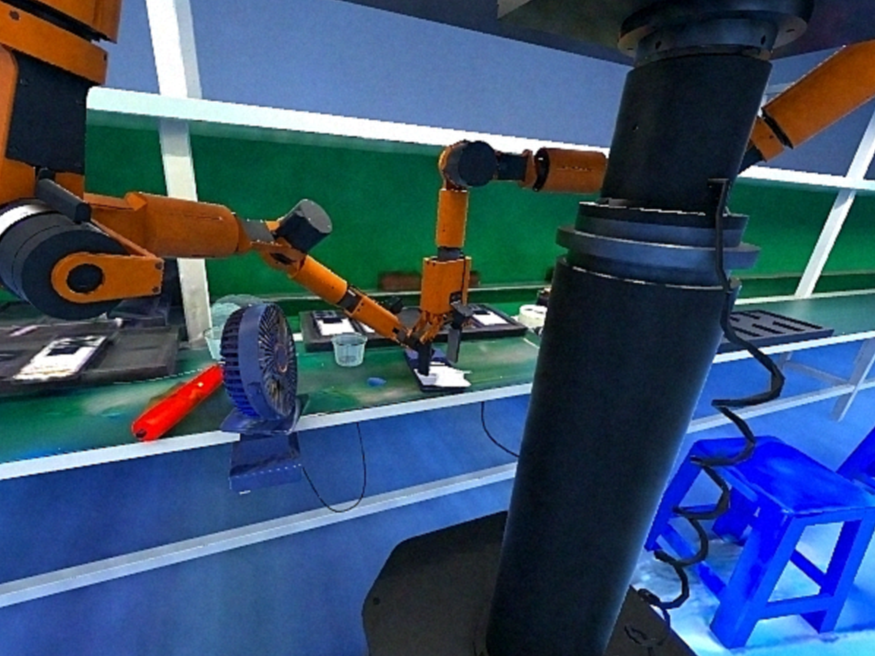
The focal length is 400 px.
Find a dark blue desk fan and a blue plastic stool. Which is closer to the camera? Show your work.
Dark blue desk fan: at (250, 355), depth ≈ 45.3 cm
Blue plastic stool: at (820, 495), depth ≈ 95.3 cm
Compare the depths: 45.3 < 95.3
Closer: dark blue desk fan
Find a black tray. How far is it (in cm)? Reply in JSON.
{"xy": [471, 331], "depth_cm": 89.2}
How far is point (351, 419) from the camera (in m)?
0.622
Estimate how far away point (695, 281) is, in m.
0.322
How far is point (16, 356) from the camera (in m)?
0.667
